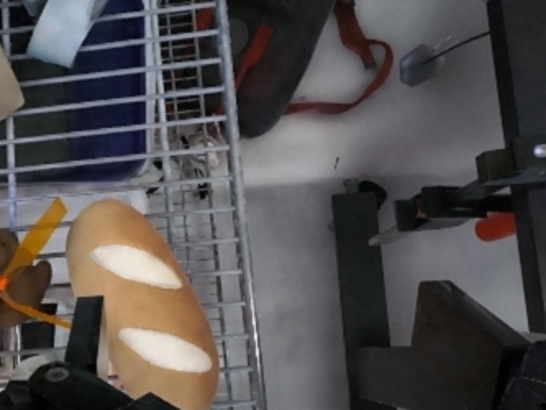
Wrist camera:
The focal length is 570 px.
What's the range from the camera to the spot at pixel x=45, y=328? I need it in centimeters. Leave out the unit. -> 65.8
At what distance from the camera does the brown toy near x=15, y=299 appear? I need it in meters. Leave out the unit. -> 0.313
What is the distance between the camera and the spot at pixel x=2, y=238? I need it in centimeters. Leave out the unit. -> 32.5
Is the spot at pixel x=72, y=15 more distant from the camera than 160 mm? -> yes
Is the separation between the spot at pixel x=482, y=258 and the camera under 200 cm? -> yes
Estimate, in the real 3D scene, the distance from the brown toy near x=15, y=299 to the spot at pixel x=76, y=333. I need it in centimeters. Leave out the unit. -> 21.9
